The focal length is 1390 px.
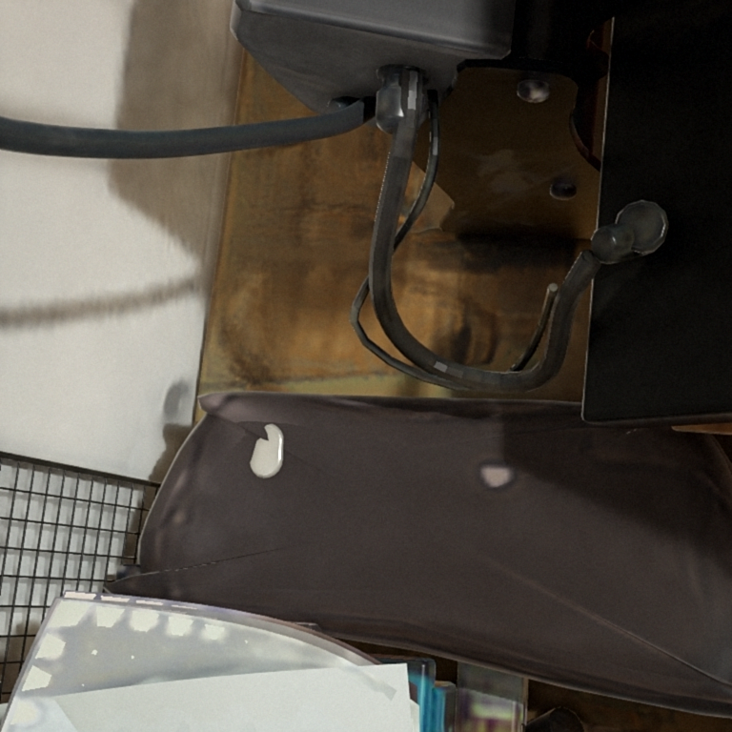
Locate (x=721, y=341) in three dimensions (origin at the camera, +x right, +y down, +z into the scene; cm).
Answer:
(13.4, -0.9, 52.6)

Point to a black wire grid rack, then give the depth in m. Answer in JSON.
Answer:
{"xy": [55, 466], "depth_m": 0.681}

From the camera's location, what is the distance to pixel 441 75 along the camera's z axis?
0.55m

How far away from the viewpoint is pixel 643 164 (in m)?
0.58

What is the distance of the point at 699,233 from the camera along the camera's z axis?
0.55 meters

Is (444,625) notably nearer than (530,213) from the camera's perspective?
Yes

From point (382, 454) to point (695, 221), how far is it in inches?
8.46

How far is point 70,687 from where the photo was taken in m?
0.56

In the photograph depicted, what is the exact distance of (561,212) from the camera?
2.351 ft

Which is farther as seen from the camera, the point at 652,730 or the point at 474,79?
the point at 652,730

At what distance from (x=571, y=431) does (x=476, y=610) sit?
0.10 m

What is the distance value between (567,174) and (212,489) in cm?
23.7

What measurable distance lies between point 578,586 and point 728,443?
13.1 cm

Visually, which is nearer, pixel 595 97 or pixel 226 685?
pixel 226 685

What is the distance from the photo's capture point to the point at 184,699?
1.773ft

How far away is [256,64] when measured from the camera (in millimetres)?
855

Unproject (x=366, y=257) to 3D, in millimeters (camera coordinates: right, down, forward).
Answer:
(0, -63, 808)

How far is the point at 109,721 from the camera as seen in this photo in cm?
55.3
